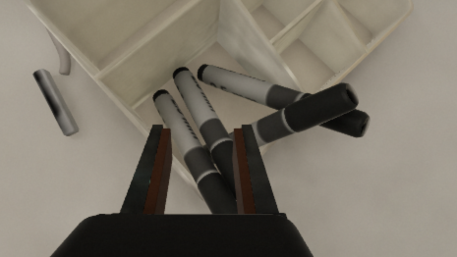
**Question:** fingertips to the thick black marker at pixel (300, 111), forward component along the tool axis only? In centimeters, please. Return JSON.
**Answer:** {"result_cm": 6.9}

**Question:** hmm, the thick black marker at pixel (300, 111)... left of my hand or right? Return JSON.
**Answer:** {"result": "right"}

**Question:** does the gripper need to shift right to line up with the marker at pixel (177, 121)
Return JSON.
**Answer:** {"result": false}

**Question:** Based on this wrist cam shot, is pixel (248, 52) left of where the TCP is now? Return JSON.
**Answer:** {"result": false}

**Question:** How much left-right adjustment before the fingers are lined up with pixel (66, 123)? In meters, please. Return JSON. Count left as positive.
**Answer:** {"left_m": 0.117}

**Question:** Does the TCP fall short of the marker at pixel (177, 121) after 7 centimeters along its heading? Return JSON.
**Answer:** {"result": true}

